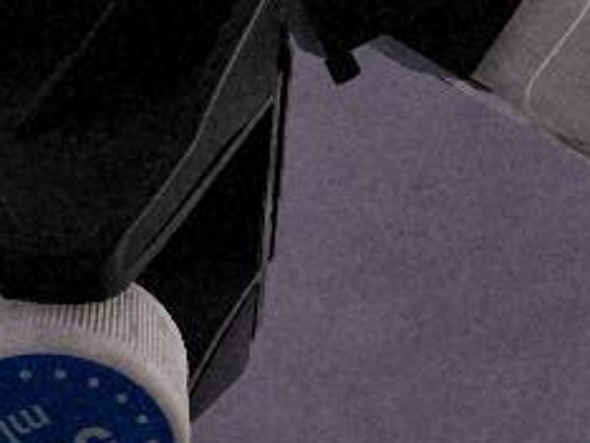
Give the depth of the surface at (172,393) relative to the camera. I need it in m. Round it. Around 0.07 metres.
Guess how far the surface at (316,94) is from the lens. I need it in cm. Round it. Around 62 centimetres.
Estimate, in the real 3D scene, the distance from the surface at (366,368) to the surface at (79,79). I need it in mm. Around 549 millimetres.
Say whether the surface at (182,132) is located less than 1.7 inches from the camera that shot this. No.
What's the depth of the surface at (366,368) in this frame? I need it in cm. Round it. Around 63 centimetres.
